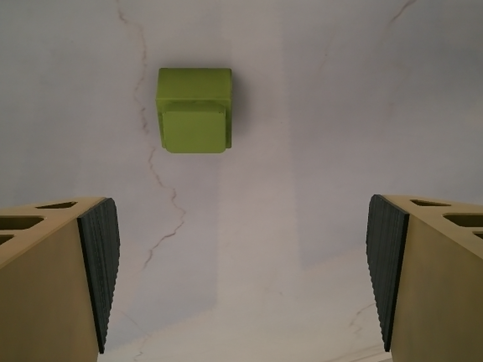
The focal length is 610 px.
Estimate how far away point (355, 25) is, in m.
0.247
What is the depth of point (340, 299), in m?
0.441
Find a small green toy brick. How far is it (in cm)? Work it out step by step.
Position in the image: (191, 113)
Endpoints: (193, 68), (193, 153)
Size in the image = 153 - 68 = 85 px
True size ≈ 3.7 cm
Distance from the camera = focal length · true size / size in the image = 610 · 3.7 / 85 = 26.6 cm
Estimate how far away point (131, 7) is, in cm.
24.0
